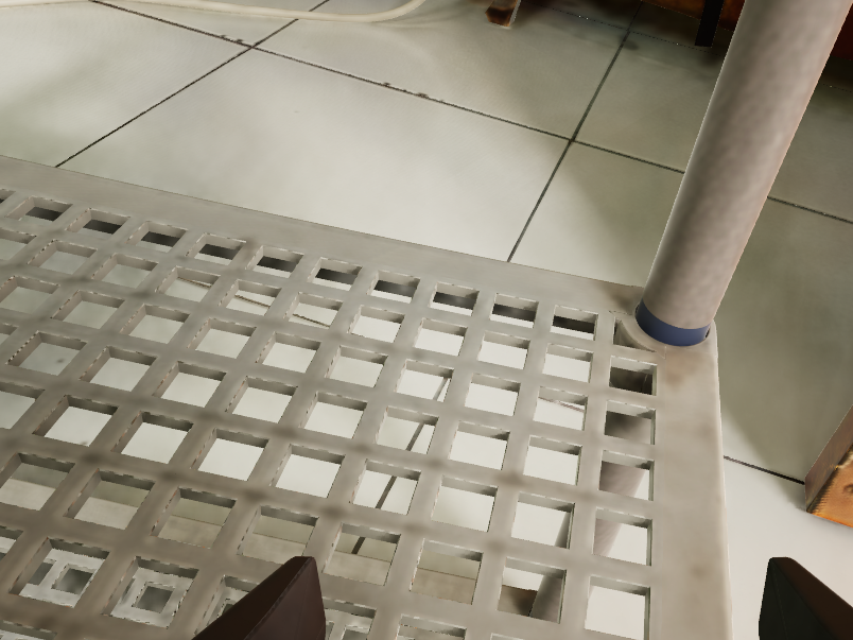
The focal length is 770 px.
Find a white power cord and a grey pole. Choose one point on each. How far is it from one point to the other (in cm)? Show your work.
White power cord: pixel (13, 2), depth ≈ 88.5 cm
Grey pole: pixel (768, 106), depth ≈ 19.3 cm
Gap in the image plane ≈ 71.8 cm
Depth gap = 88.5 - 19.3 = 69.2 cm
Distance = √(gap in the image plane² + depth gap²) = √(71.8² + 69.2²) = 99.7 cm
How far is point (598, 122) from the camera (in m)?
0.930
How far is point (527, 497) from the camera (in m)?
0.196
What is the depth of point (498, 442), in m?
0.530
